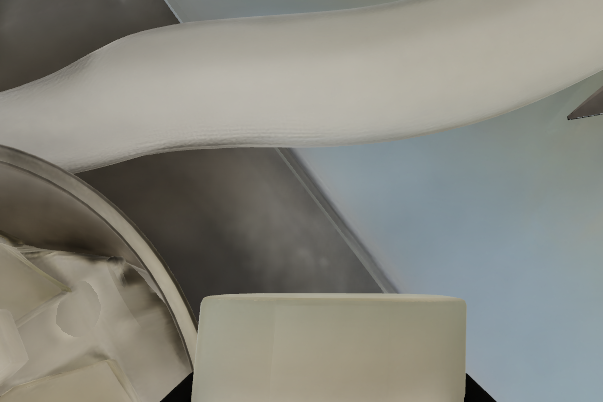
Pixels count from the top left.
<question>Which way must you shift to be aligned with the long white radish at pixel x=519, y=57: left or right?
(A) right
(B) left</question>
<answer>A</answer>
<question>In gripper-forward terms, how far away is the long white radish at pixel x=519, y=57 from the tips?
(A) 45 mm
(B) 87 mm</question>
<answer>B</answer>
<question>in gripper-cam coordinates, is the long white radish at pixel x=519, y=57 an up move or a down move?
(A) down
(B) up</question>
<answer>B</answer>
